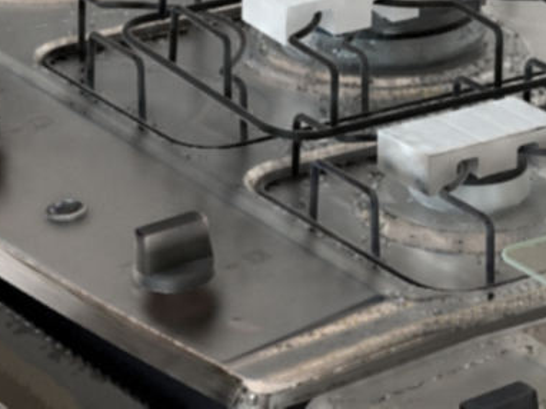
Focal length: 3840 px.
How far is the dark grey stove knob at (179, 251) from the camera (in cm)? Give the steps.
Physical size ≈ 4.1 cm
Edge pixels: (134, 260), (211, 246)
Apparent size = √((211 − 134)² + (260 − 246)²) = 78 px
Depth = focal length × physical size ÷ apparent size = 3840 × 4.1 ÷ 78 = 201.8 cm
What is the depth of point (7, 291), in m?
2.104
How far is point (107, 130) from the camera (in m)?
2.180
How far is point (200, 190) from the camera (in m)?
2.096
